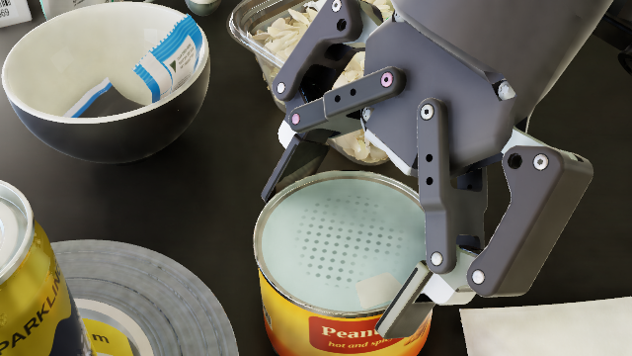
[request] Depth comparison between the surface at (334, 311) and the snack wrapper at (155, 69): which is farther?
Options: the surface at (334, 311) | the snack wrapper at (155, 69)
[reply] the snack wrapper at (155, 69)
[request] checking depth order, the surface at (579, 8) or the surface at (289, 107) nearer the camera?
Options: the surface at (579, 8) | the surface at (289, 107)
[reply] the surface at (579, 8)
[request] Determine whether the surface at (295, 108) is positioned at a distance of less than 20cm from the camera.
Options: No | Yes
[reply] No
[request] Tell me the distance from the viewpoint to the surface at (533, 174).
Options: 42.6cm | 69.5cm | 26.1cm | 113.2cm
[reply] 26.1cm
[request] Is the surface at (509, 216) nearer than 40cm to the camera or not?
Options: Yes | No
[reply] Yes
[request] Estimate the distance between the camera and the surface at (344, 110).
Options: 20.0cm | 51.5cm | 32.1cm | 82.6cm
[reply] 32.1cm
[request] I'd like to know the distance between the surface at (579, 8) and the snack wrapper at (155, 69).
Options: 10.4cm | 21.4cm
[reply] 21.4cm
